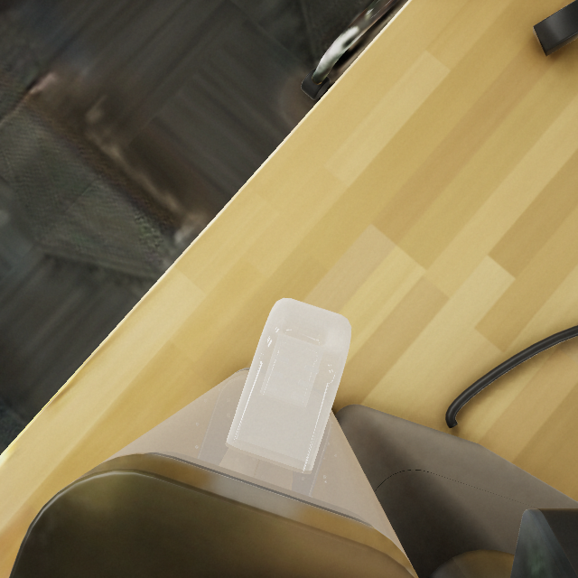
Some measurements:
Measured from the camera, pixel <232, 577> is 10 cm away.
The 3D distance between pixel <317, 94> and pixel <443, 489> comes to 107 cm.
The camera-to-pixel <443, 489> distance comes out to 18 cm.
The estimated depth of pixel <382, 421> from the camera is 33 cm.
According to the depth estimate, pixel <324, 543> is 10 cm from the camera.
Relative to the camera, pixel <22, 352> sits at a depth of 114 cm.
